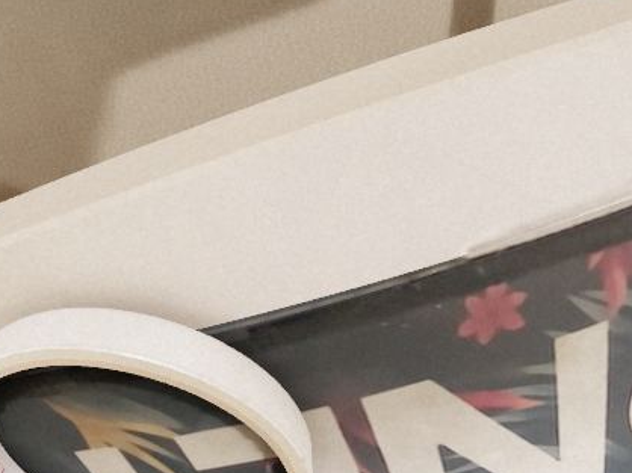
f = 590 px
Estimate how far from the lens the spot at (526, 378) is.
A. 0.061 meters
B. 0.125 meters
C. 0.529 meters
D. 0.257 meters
B
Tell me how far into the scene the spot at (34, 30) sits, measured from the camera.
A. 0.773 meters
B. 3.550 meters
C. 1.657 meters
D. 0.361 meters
A
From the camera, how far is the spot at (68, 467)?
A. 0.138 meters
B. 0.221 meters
A
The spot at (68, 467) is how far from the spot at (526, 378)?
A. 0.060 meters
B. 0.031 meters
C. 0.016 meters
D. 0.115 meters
D
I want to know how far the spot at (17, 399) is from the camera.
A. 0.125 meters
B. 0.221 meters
A
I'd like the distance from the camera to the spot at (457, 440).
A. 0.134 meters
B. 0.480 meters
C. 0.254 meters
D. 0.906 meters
A
